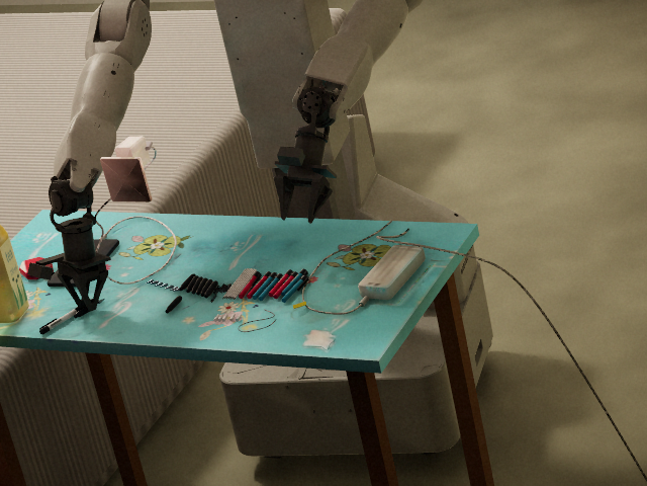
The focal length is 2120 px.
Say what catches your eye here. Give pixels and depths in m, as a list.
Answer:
- white paper scrap (318, 336): 3.699 m
- square panel (120, 185): 3.626 m

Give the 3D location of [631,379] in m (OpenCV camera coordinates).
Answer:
(0.679, 0.300, 4.681)

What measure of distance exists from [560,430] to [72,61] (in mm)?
1913

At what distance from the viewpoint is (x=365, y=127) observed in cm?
467.1

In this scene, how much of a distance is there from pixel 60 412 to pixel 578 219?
153.7 centimetres

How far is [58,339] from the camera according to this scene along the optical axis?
3.883 metres

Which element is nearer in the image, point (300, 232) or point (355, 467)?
point (300, 232)

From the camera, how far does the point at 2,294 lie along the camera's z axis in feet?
12.915

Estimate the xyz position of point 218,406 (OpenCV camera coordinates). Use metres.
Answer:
(-0.243, 0.379, 4.924)

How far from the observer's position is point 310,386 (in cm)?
446.7

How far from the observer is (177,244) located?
4.125m

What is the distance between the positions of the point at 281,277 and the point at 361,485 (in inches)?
30.99

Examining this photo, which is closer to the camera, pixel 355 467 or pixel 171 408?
pixel 355 467

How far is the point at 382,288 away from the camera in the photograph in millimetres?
3756

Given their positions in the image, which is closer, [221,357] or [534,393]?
[221,357]

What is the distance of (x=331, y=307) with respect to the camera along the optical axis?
3.787 meters

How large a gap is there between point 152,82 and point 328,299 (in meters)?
1.832

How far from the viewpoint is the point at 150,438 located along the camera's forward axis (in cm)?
485.9
